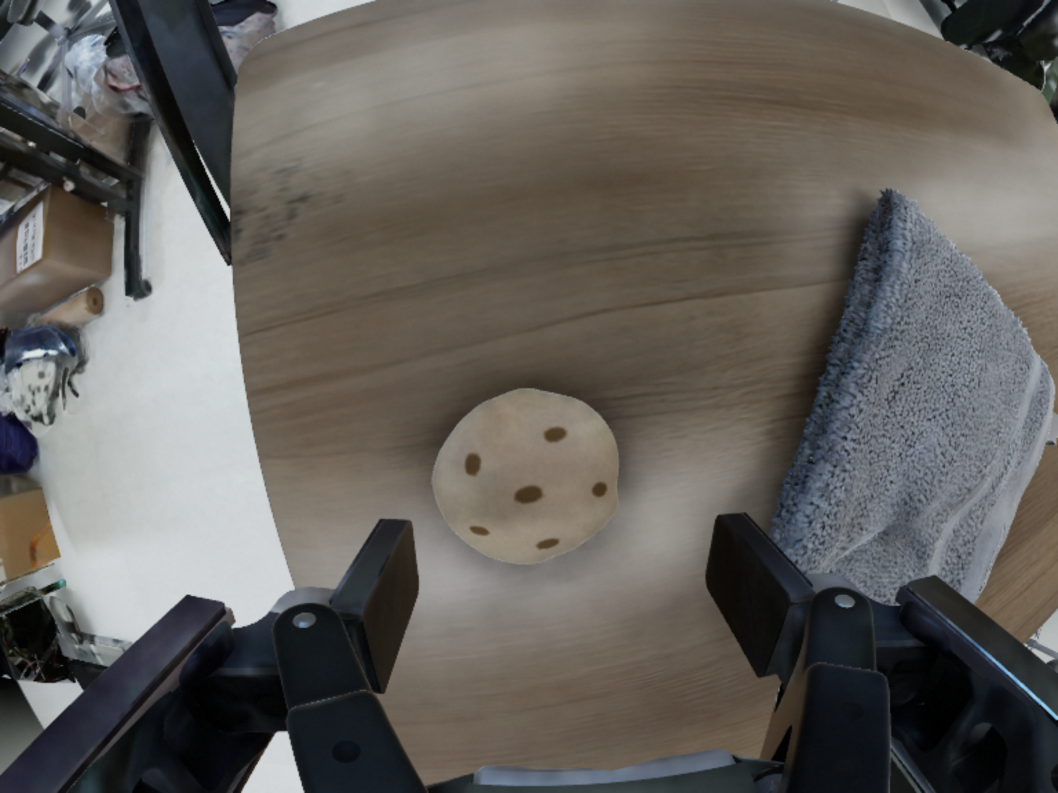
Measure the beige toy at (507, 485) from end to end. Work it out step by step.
Actual size ~ 5.3 cm
Opposite edges: (445, 517), (612, 433)
Size in the image = sqrt((612 - 445)**2 + (517 - 433)**2) = 187 px
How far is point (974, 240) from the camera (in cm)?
15.5
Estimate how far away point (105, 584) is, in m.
0.824
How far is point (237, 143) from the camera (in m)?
0.144
